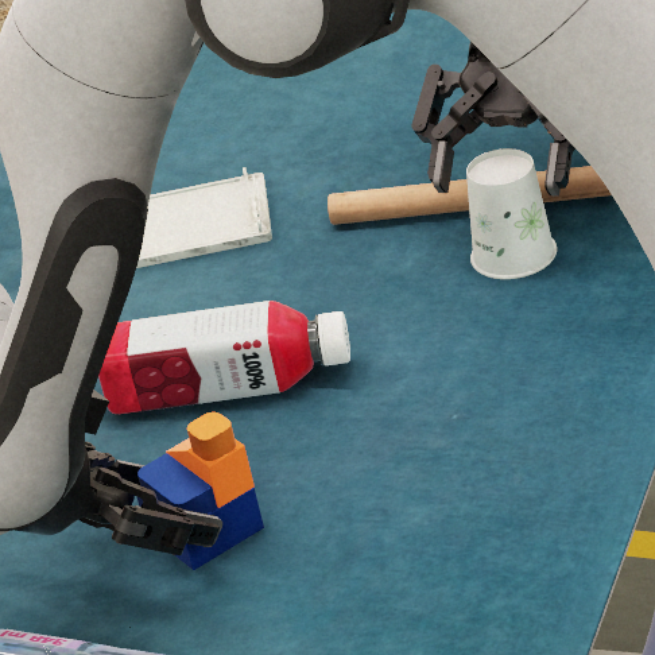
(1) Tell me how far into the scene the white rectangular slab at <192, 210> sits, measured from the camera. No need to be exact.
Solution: approximately 2.3 m
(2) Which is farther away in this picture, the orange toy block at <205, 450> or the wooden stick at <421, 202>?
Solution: the wooden stick
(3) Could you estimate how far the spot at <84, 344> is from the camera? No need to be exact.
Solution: approximately 1.6 m
